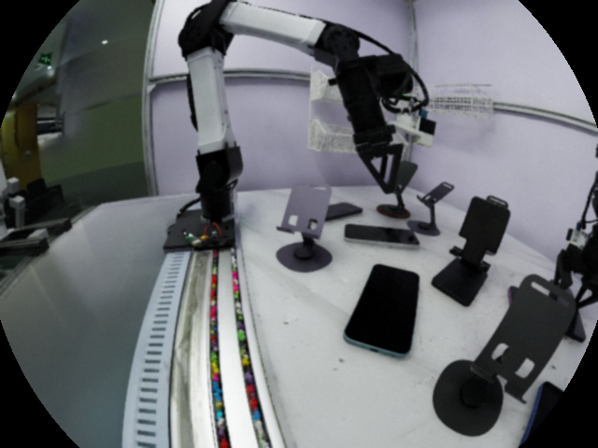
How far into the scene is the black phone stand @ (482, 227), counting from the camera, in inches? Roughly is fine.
9 inches
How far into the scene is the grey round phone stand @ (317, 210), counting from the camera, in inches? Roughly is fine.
12 inches
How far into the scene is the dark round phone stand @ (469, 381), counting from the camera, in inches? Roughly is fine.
5 inches
